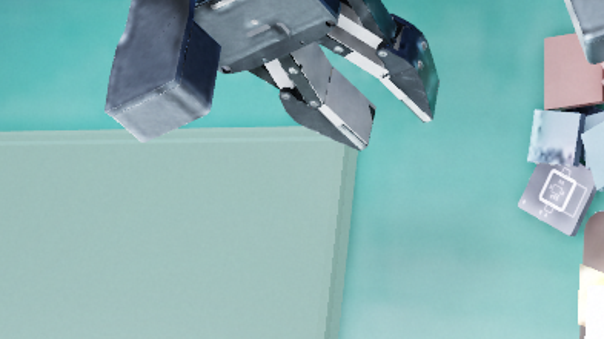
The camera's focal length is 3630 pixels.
Q: How far away from the viewer does the point at <446, 198> sit? Reply in plain English.
A: Close to 2.0 m.
Q: the camera and the point at <354, 132> less than 4 m apart? Return a boolean.
A: true
Q: Please tell me the depth of the point at <368, 148> as seen from the camera. Reply in plain English.
A: Looks like 2.0 m.
Q: Depth of the point at <598, 315> from the viewer? Reply in plain English.
A: Depth: 1.4 m.
Q: distance camera the point at <365, 235>
Reply in plain English.
A: About 2.0 m.
Q: How far away does the point at <154, 132> sit from the point where this was shot? Reply in plain English.
A: Depth: 1.8 m.
Q: From this vantage point, how far off is the point at <469, 149>? Reply in plain English.
A: Its depth is about 2.0 m.
